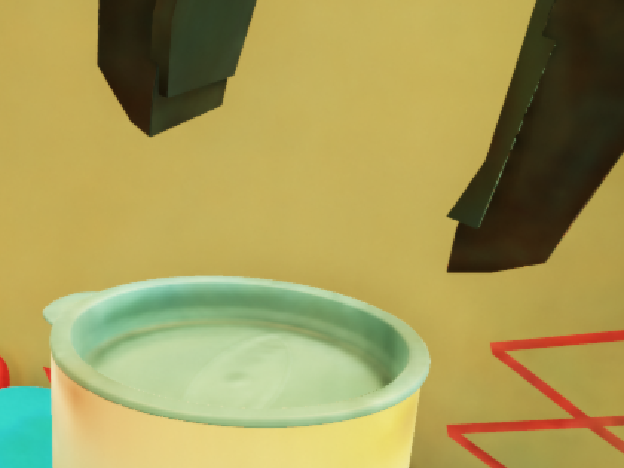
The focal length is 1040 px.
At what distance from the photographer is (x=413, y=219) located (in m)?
0.23

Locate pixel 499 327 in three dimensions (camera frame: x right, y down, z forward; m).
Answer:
(0.040, 0.020, 0.228)

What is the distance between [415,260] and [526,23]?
5.4 centimetres

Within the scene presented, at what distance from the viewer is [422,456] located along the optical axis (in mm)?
239

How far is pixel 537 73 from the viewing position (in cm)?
11.7

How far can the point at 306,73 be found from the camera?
23.8 cm

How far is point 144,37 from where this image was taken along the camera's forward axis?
130 mm

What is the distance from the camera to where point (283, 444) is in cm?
15.0

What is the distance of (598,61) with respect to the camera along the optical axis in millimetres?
115

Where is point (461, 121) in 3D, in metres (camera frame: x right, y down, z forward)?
(0.031, -0.023, 0.225)

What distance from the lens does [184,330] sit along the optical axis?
20.1 centimetres

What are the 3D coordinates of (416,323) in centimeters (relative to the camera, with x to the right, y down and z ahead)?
(2.3, 2.0, 23.5)

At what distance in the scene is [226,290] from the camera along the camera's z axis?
20.5 cm
